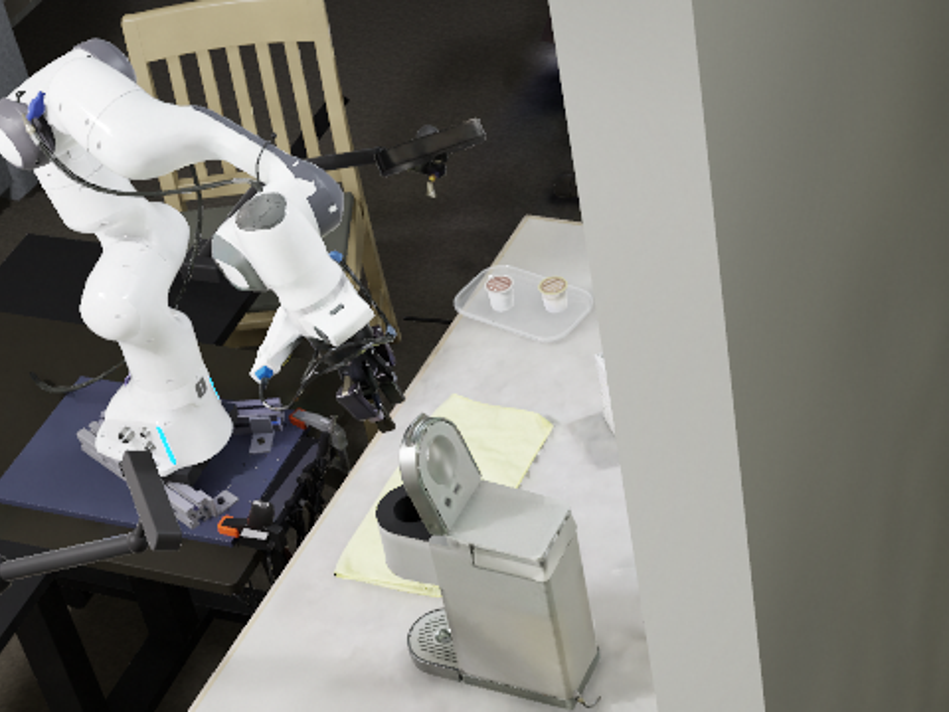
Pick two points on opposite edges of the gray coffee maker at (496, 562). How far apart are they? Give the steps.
Real size ≈ 23.8 cm
Edges: (406, 579), (578, 547)
Size in the image = √((578 - 406)² + (579 - 547)²) = 175 px
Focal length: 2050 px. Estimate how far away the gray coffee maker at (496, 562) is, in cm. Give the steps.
Depth = focal length · real size / size in the image = 2050 · 23.8 / 175 = 278.8 cm
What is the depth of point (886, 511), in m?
2.18
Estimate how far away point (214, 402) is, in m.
3.20
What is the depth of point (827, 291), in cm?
183.6
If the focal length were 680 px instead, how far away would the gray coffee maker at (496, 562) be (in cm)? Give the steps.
Depth = focal length · real size / size in the image = 680 · 23.8 / 175 = 92.5 cm
